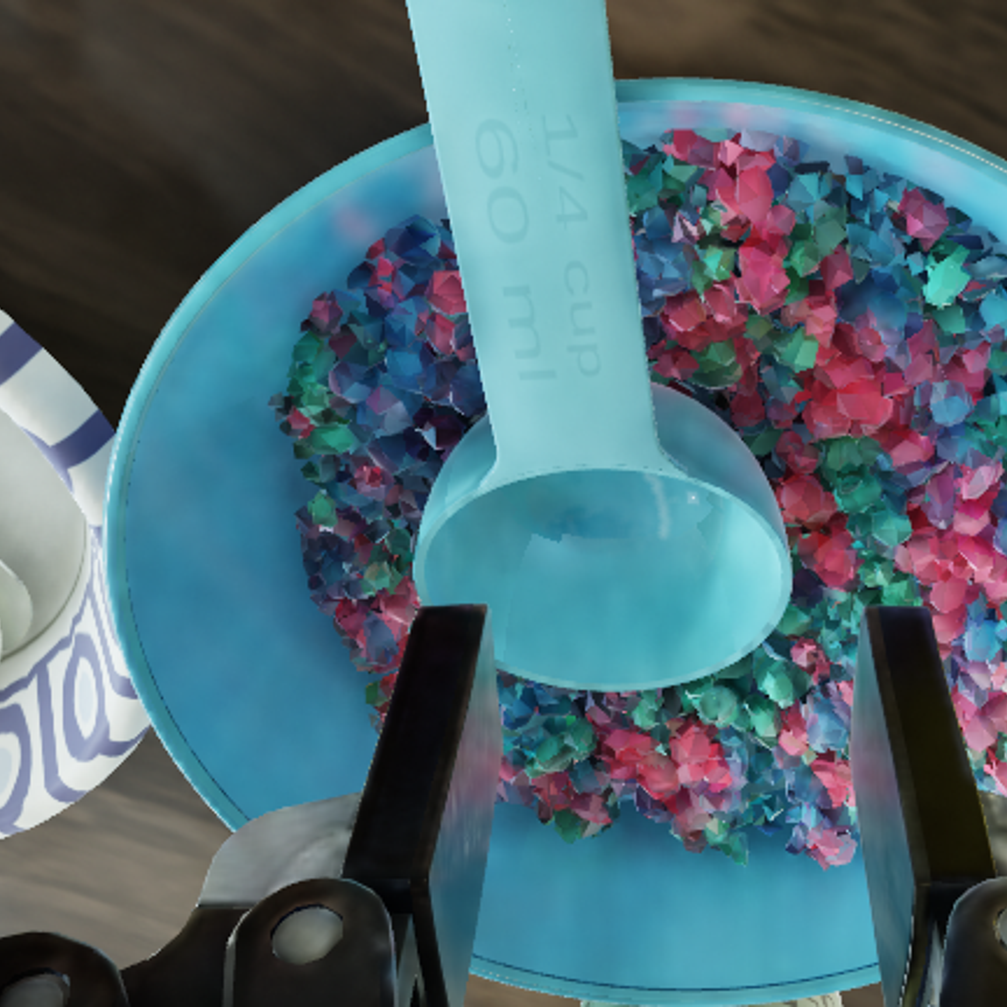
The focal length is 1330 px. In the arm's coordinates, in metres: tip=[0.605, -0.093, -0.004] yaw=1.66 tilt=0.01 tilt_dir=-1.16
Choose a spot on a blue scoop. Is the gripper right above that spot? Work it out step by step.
Blue scoop: at (588, 574)
Spot straight below the gripper: (681, 341)
Error right in the picture ≈ -0.018 m
Error up in the picture ≈ -0.054 m
Picture right, in the arm's axes = (cos(yaw), sin(yaw)) = (cos(1.66), sin(1.66)) = (-0.089, 0.996)
Picture up, in the arm's axes = (-sin(yaw), cos(yaw)) = (-0.996, -0.089)
Move = error right × picture right + error up × picture up = -0.018 × (-0.089, 0.996) + (-0.054) × (-0.996, -0.089) = (0.055, -0.013) m
New position = tip + move = (0.605, -0.093) + (0.055, -0.013) = (0.660, -0.106) m
Distance to move = √(0.055² + (-0.013)²) = 0.057 m
Lined up (within 0.02 m)? 0.057 ≥ 0.02, so no
